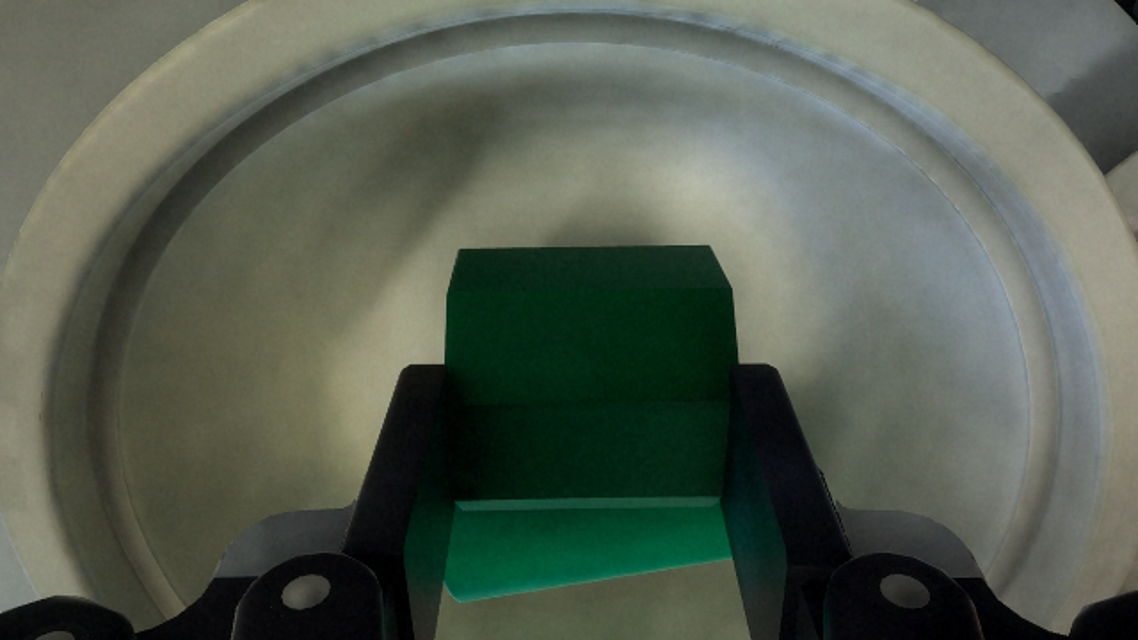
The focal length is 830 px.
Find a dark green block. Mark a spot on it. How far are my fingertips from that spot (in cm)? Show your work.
Where the fingertips would meet: pixel (590, 425), depth ≈ 11.7 cm
Dark green block: pixel (609, 338), depth ≈ 11.0 cm
Ahead = object depth − fingertip depth = 11.0 − 11.7 = -0.7 cm
Right of the fingertips ≈ 0.2 cm
Down from the fingertips ≈ -1.2 cm
Total distance = √(ahead² + right² + down²) = √((-0.7)² + 0.2² + (-1.2)²) = 1.4 cm
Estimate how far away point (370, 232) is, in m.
0.150
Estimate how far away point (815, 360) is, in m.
0.160
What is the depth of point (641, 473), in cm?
11.2
